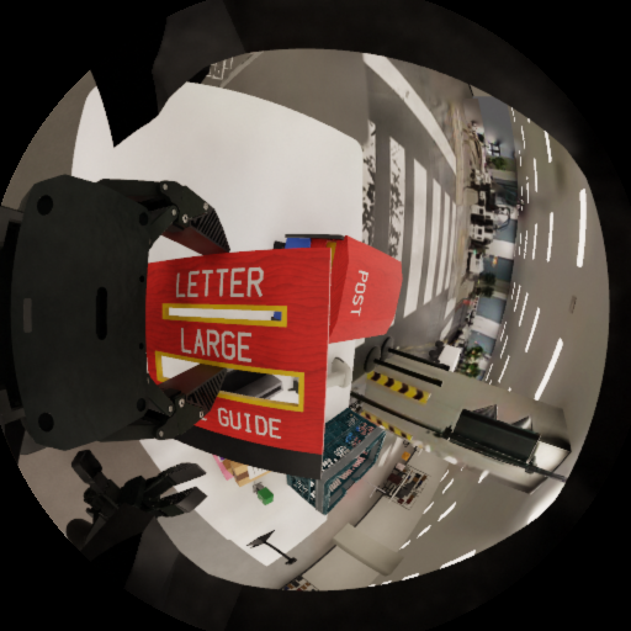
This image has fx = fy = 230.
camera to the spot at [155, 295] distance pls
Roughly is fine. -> 19 cm
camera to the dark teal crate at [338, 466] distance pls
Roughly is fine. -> 54 cm
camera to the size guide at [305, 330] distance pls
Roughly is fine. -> 16 cm
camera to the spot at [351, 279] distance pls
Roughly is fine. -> 30 cm
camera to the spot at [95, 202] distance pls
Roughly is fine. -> 4 cm
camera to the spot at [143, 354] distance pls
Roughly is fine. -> 7 cm
